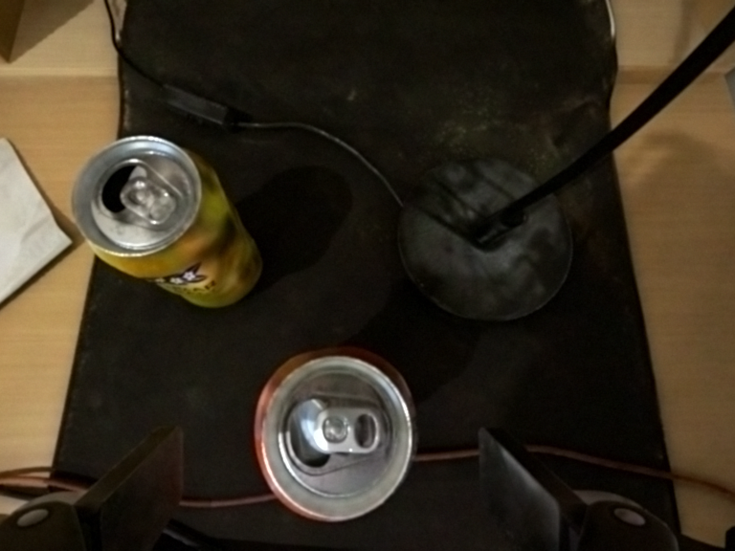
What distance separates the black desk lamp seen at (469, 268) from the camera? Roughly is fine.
0.26 meters
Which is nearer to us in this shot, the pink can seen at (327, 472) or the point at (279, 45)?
The pink can seen at (327, 472)
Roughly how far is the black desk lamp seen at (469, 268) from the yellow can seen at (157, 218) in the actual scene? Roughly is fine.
0.19 meters
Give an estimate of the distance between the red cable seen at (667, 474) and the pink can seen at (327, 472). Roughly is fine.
0.25 meters
